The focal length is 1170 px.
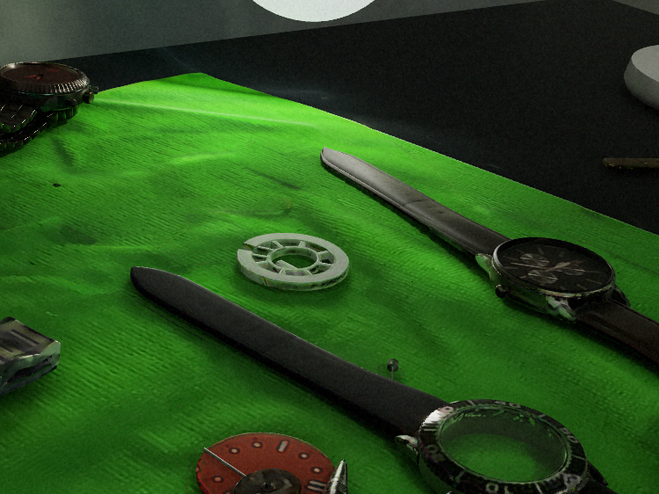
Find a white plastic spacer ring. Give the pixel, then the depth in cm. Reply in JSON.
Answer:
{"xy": [279, 274], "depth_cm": 37.7}

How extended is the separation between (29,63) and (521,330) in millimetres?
252

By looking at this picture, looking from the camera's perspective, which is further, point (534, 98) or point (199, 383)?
point (534, 98)

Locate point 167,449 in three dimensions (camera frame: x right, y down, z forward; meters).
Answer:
(-0.041, 0.051, 0.293)

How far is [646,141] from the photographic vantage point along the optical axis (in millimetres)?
548

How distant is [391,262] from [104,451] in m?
0.14

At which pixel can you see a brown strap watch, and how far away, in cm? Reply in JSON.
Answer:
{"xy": [553, 280], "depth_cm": 38.0}

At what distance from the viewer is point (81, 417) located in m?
0.30

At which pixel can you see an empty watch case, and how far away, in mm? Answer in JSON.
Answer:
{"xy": [450, 461], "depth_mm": 282}

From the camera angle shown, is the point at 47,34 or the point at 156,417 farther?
the point at 47,34

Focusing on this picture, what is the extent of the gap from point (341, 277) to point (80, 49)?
31.6 centimetres

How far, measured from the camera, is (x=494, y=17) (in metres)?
0.74

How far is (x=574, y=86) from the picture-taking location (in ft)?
2.03

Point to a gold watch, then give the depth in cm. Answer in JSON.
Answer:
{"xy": [622, 164], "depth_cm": 51.1}

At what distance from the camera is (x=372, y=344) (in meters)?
0.35

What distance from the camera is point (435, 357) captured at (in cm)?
34.7

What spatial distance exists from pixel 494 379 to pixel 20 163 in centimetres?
21.1

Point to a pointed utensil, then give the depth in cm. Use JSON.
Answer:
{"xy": [336, 484], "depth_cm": 27.3}

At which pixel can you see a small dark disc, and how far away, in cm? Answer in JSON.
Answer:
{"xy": [263, 485], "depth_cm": 27.2}

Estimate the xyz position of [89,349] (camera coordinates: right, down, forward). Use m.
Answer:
(-0.068, 0.029, 0.332)

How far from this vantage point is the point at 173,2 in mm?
666

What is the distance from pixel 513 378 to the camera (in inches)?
13.40

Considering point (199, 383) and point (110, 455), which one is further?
point (199, 383)
